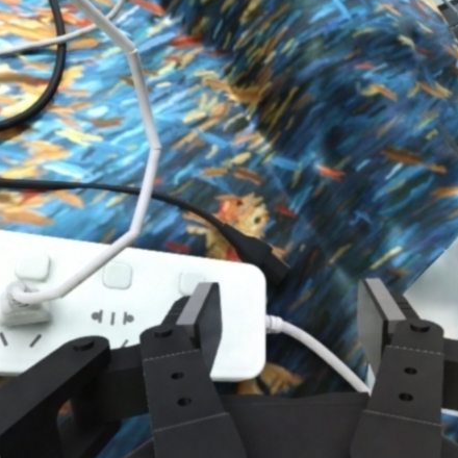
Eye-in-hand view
To point the jaws dead-on at the spot at pixel [215, 123], how much should they move horizontally and vertically in the gripper's frame? Roughly is fine. Reply in plain English.
5 cm left and 6 cm up to line up with the spot at pixel [215, 123].
Q: lateral offset of the black power cable at [29, 113] from the end effector's fingertips. Roughly is fine. Tell me briefly.
Just about 16 cm left.
Is the closest approach of the TCP's axis to the black connector within 2 cm?
No
Would the hand remain short of the black connector following a 9 cm forward move along its axis?
Yes
The black power cable at [29, 113] — how far ahead of the fingertips along the approach axis? Roughly is fine. Tell me briefly.
15 cm or so.
